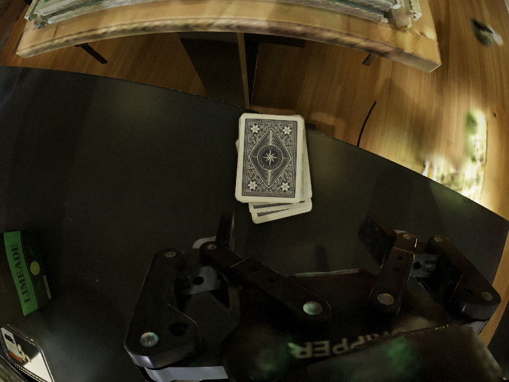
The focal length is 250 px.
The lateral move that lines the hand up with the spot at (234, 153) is 5 centimetres left.
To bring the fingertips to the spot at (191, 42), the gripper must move 12 centimetres left, 18 centimetres up and 23 centimetres forward.
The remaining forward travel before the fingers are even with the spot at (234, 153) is 10 centimetres.
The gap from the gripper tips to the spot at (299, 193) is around 8 centimetres.
